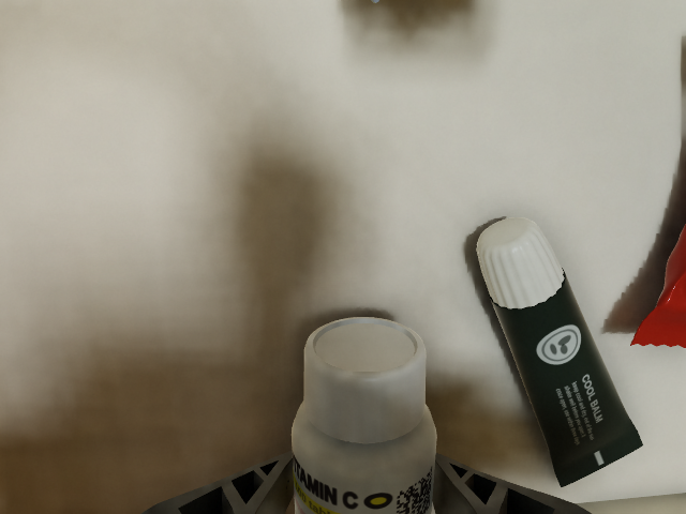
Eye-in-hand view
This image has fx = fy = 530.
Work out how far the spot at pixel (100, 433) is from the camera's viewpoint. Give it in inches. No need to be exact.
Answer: 5
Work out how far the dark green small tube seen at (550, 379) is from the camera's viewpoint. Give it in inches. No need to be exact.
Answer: 5
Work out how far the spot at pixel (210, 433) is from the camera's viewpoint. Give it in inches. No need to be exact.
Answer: 5
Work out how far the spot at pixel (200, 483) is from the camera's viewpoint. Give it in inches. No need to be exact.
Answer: 5
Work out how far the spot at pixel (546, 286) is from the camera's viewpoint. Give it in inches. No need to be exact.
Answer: 4
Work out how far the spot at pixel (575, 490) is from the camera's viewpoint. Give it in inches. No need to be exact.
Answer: 6
